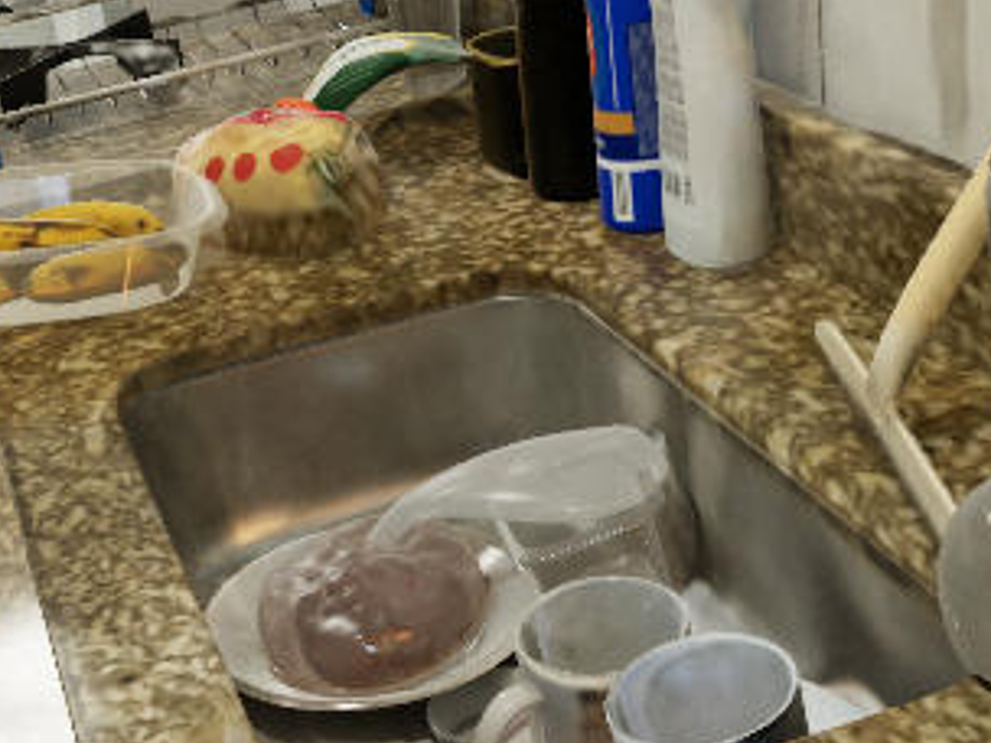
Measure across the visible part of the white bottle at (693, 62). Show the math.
Physical span ~ 5.8 cm
Edge pixels: (655, 66), (752, 58)
Span in pixels = sqrt((752 - 655)**2 + (66 - 58)**2) = 97 px
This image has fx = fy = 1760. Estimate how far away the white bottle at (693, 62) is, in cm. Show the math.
Distance = focal length * physical span / span in pixels = 1760 * 5.8 / 97 = 105.2 cm
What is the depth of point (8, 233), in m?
1.26
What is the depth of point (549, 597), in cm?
87.4
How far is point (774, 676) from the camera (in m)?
0.79
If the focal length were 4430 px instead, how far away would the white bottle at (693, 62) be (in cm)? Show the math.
Distance = focal length * physical span / span in pixels = 4430 * 5.8 / 97 = 264.9 cm
